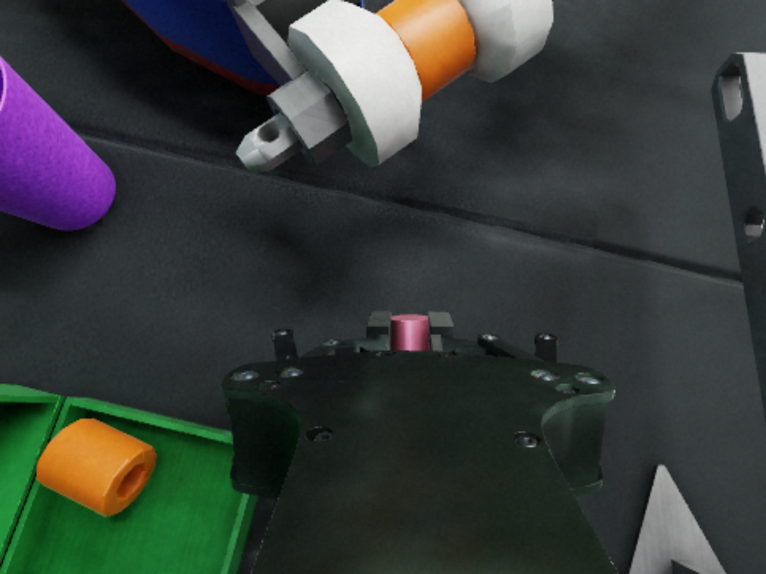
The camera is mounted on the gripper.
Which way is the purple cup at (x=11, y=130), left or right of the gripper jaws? left
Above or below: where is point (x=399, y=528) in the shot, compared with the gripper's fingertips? below
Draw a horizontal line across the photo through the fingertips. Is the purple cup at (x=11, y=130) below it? no
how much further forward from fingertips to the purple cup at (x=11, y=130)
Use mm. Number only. 22
